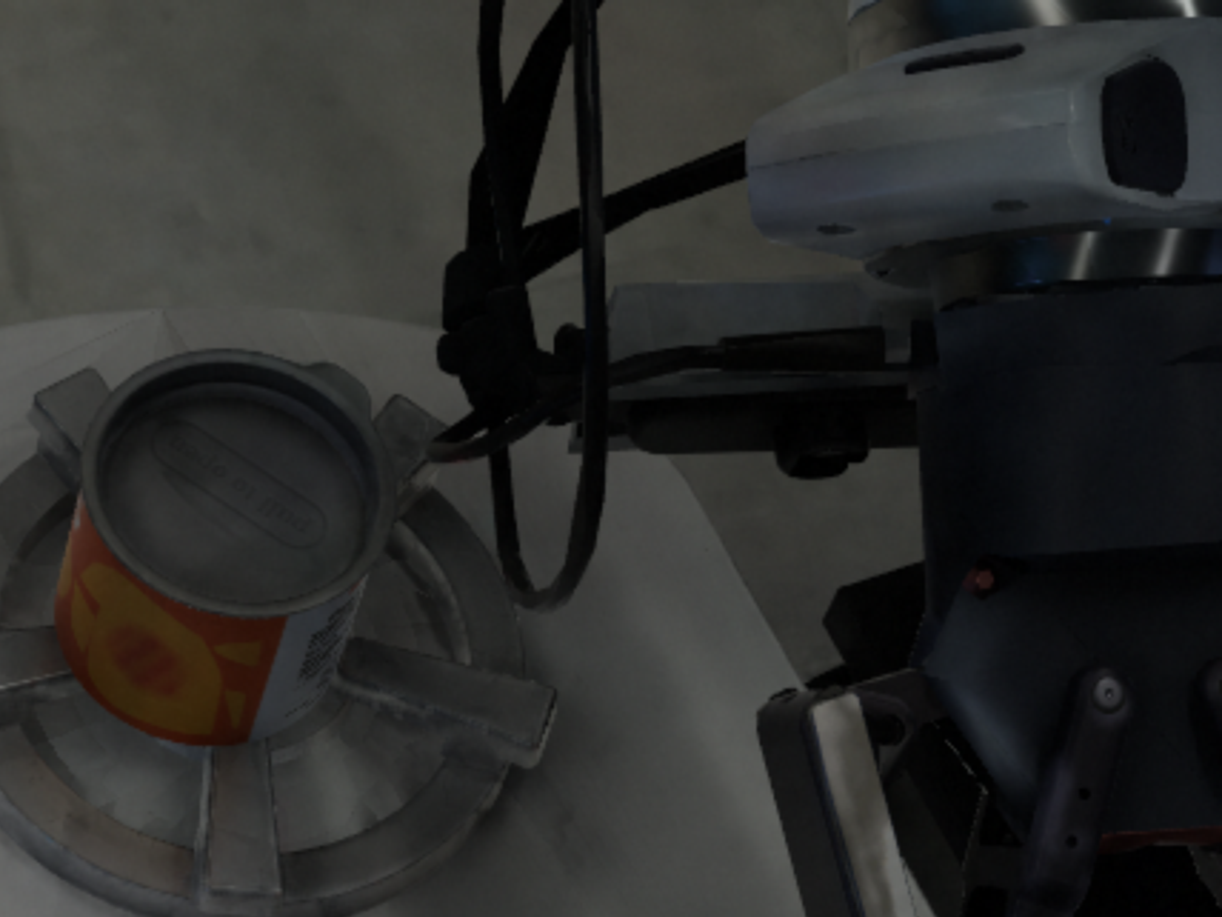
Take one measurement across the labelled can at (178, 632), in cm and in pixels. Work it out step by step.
Actual span ≈ 6.2 cm
Edges: (54, 596), (332, 677)
Apparent span = √((332 − 54)² + (677 − 596)²) = 290 px
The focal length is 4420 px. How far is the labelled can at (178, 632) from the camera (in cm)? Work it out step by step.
Distance = focal length × actual span ÷ apparent span = 4420 × 6.2 ÷ 290 = 94.5 cm
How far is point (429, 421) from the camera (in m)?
0.99
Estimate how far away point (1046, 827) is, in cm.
79.6
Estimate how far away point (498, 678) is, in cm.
96.3
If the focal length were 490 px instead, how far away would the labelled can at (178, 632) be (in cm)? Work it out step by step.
Distance = focal length × actual span ÷ apparent span = 490 × 6.2 ÷ 290 = 10.5 cm
